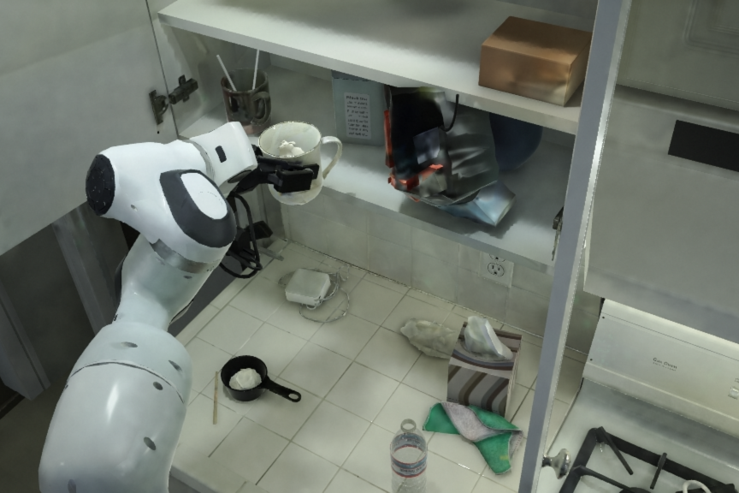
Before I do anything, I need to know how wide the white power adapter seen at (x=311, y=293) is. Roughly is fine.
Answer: roughly 0.1 m
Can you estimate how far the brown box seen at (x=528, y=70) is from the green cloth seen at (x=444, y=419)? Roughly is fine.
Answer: That's roughly 0.7 m.
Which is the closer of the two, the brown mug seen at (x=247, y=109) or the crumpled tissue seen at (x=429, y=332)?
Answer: The brown mug, by the look of it.
